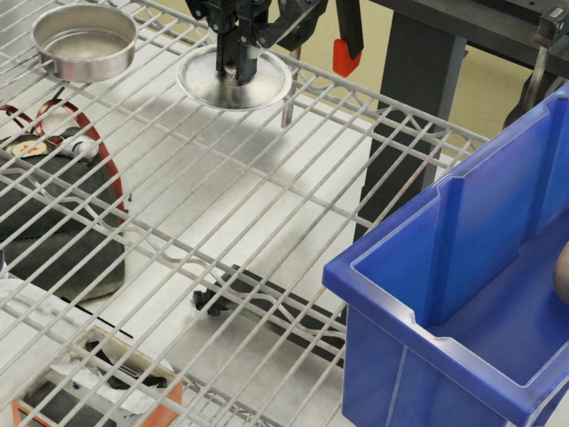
1. What's the camera depth reading for the metal bowl located at <112, 33> (centimeters)? Use a full sentence.
The metal bowl located at <112, 33> lies at roughly 91.3cm from the camera.
2. camera to the metal lid located at <218, 87> distance pls
In centimeters, please. Use a full sentence.
The camera is separated from the metal lid located at <218, 87> by 78.7cm.
3. The spot at pixel <527, 0> is how far from the camera (centimeters)? Use a full sentence.
The spot at pixel <527, 0> appears at a camera distance of 92.6cm.
4. Depth to the spot at pixel <156, 401>, please. In centimeters, please. Use a full sentence.
The camera's distance to the spot at pixel <156, 401> comes out to 61.5cm.
5. what's the real distance the spot at pixel <151, 422> to the metal lid located at <218, 87>
In centimeters, please. Use a full sentence.
The straight-line distance between the spot at pixel <151, 422> and the metal lid located at <218, 87> is 43.6cm.
6. Which is further off, the spot at pixel <79, 412> or the spot at pixel <485, 233>? Use a full sentence.
Of the two, the spot at pixel <79, 412> and the spot at pixel <485, 233>, the farther is the spot at pixel <79, 412>.
